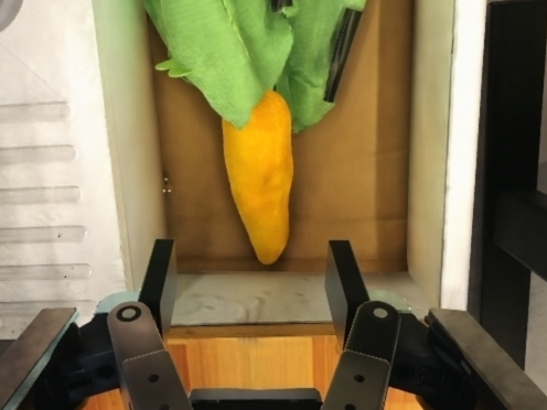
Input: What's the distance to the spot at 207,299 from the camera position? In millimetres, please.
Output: 282 millimetres
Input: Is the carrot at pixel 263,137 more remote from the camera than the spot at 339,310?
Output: Yes
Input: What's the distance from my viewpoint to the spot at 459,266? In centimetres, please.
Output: 24.5 centimetres
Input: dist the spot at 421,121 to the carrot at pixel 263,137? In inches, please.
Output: 3.3 inches
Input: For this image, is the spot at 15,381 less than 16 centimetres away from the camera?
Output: Yes
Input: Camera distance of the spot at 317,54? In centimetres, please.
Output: 28.9 centimetres
